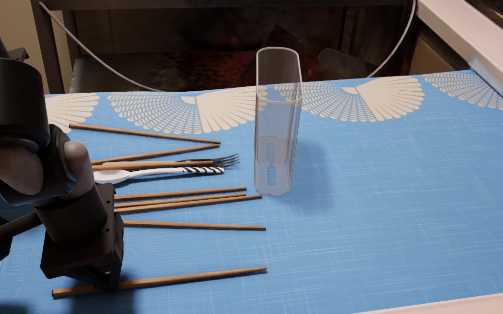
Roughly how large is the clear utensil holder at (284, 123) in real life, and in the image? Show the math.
Actual size ≈ 20.4 cm
Edge pixels: (277, 194), (280, 47)
Size in pixels = sqrt((280 - 277)^2 + (194 - 47)^2) = 147 px
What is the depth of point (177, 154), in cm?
78.8
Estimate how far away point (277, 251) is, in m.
0.645
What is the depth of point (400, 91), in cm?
96.1
